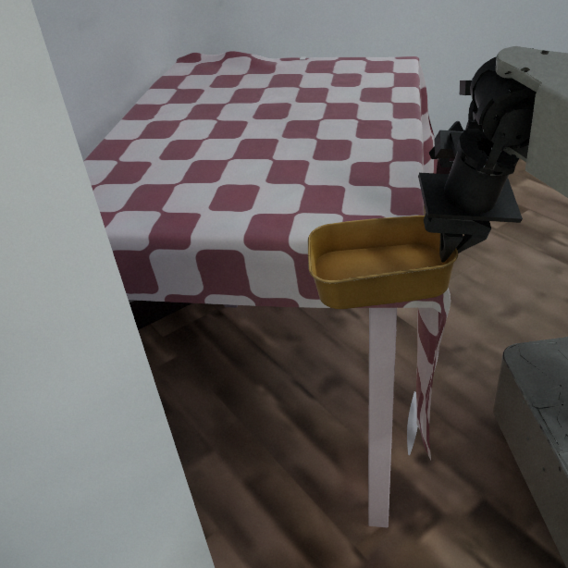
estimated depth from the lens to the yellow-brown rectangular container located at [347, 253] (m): 0.8
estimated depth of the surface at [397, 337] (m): 1.8
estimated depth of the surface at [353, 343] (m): 1.8
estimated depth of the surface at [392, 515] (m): 1.4
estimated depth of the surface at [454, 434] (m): 1.5
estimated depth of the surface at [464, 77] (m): 2.3
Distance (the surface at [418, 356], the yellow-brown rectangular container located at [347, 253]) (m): 0.4
